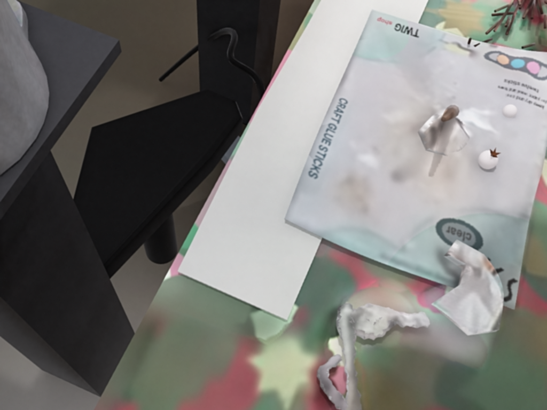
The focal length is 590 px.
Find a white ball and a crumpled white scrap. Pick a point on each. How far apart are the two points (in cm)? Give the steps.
White ball: at (489, 160), depth ≈ 39.0 cm
Crumpled white scrap: at (467, 309), depth ≈ 34.7 cm
Offset in the image plane ≈ 9.4 cm
Depth offset = 39.0 − 34.7 = 4.3 cm
Total distance = √(offset in the image plane² + depth offset²) = √(9.4² + 4.3²) = 10.3 cm
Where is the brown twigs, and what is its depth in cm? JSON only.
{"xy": [494, 26], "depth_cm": 45.5}
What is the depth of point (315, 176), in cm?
38.3
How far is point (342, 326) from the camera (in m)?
0.337
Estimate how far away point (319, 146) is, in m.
0.395
